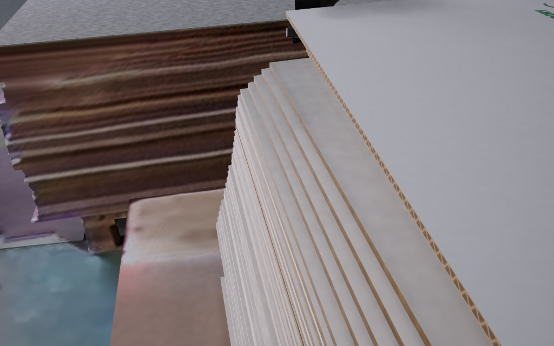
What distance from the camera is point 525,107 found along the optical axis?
30.5cm

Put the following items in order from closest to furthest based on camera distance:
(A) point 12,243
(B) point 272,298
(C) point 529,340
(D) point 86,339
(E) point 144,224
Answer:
(C) point 529,340
(B) point 272,298
(E) point 144,224
(D) point 86,339
(A) point 12,243

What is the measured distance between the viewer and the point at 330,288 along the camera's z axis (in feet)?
0.834

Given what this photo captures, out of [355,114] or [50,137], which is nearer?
[355,114]

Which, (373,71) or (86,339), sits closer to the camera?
(373,71)

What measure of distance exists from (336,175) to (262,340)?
10.7 cm

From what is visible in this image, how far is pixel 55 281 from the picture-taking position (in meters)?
1.769

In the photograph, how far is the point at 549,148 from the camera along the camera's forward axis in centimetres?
26.4

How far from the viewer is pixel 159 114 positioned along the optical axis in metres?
1.725

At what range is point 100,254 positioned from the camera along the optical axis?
1.880 meters

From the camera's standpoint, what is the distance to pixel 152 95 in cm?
169.5

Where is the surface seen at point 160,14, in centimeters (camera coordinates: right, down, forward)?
(-35.5, -48.3, 178.4)

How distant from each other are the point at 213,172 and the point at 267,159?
4.898 ft

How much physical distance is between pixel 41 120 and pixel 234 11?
2.130 ft

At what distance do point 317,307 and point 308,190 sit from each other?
76 millimetres

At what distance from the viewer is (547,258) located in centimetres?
19.6

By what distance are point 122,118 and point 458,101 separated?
150.1 centimetres

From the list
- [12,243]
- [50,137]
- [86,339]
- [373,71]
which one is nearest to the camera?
[373,71]

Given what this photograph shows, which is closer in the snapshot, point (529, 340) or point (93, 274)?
point (529, 340)

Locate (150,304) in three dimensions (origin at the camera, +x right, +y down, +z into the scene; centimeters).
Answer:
(-11.0, 11.3, 50.6)

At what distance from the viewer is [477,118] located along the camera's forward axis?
11.69 inches

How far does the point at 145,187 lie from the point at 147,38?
0.470m

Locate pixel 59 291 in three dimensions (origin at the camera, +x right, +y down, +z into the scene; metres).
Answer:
(-0.642, 0.350, 1.728)
